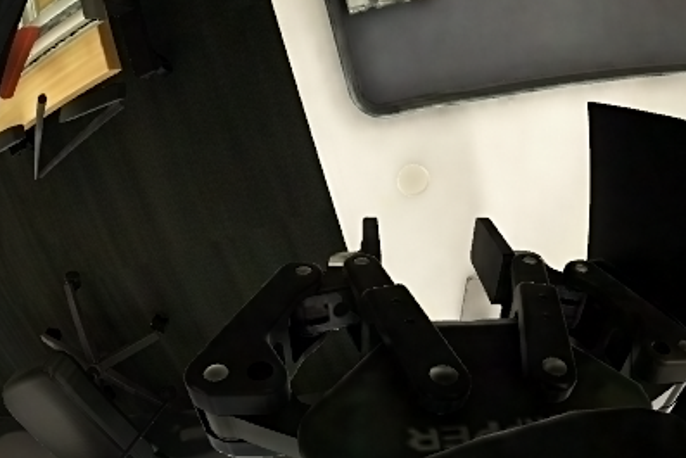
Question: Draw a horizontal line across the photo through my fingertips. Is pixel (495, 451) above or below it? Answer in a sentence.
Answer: In the photo, pixel (495, 451) is below the fingertips.

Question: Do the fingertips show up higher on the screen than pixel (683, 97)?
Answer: No.

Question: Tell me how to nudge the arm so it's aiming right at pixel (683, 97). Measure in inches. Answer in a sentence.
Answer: The sideways and vertical offset from the gripper's axis to pixel (683, 97) is 13.9 in right and 3.2 in up.

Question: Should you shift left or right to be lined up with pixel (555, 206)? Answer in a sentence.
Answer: In the photo, pixel (555, 206) is found to the right of the gripper.

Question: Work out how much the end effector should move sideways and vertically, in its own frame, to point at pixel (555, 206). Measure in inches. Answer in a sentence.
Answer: To line the gripper up with pixel (555, 206) in its own frame, it should move 7.2 in right and 2.5 in down.

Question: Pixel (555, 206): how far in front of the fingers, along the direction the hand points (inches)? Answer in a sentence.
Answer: In the pointing direction, the distance still to close between the jaws and pixel (555, 206) is 8.0 in.

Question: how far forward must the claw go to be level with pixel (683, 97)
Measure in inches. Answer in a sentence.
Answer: Ignoring sideways offset, pixel (683, 97) is ahead of the fingertips along the gripper's axis by 8.3 in.

